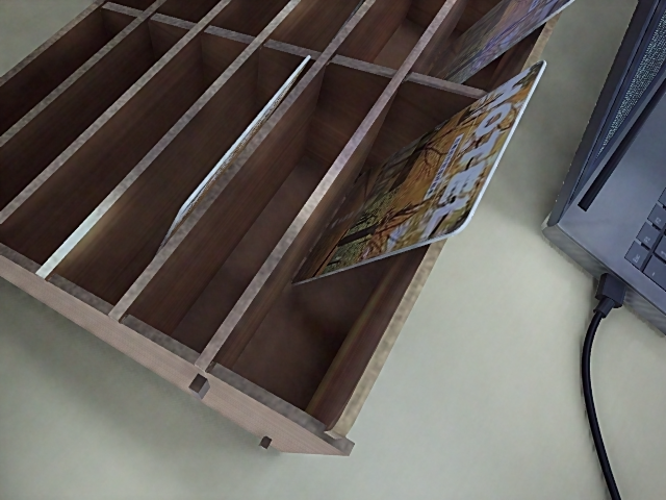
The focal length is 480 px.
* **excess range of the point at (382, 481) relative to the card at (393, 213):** 9 cm.
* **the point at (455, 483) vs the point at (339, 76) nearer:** The point at (339, 76).
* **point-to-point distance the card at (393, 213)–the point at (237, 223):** 6 cm.
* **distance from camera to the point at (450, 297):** 26 cm.
